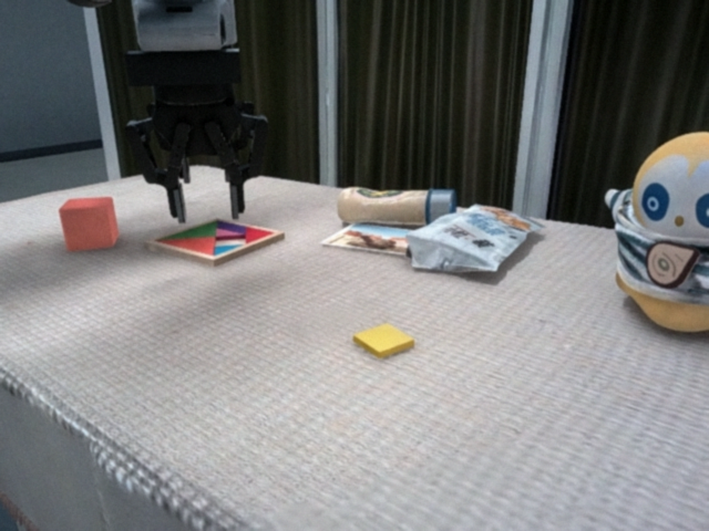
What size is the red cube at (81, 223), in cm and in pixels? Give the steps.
Actual span ≈ 6.3 cm
Edge pixels: (62, 226), (116, 220)
Apparent span = √((116 - 62)² + (226 - 220)²) = 54 px
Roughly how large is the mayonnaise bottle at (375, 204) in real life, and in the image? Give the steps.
Actual span ≈ 11.7 cm
Edge pixels: (338, 204), (425, 206)
Apparent span = √((425 - 338)² + (206 - 204)²) = 87 px
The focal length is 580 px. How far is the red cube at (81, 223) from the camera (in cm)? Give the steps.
Depth = focal length × actual span / apparent span = 580 × 6.3 / 54 = 67.7 cm
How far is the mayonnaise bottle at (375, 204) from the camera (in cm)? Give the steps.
Depth = focal length × actual span / apparent span = 580 × 11.7 / 87 = 78.0 cm
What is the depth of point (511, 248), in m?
0.643
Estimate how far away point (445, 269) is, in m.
0.616
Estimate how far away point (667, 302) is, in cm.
47.0
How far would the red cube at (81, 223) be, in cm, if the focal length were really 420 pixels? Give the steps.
Depth = focal length × actual span / apparent span = 420 × 6.3 / 54 = 49.0 cm
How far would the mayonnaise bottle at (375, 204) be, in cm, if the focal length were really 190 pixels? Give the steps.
Depth = focal length × actual span / apparent span = 190 × 11.7 / 87 = 25.6 cm
